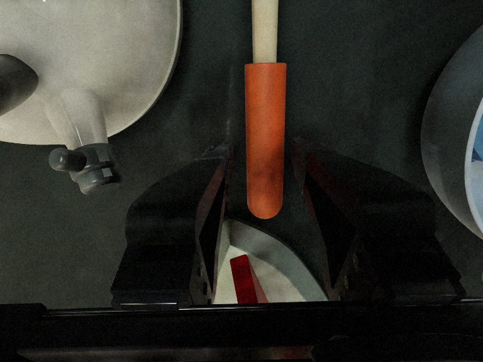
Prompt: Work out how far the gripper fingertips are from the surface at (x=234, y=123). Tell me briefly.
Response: That's about 1.9 cm.

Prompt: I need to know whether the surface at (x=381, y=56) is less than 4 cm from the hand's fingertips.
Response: nope

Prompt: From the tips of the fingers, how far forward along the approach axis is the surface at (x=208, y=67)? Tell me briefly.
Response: Estimated 2.0 cm.

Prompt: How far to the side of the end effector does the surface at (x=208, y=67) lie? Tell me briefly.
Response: Something like 2.9 cm left.

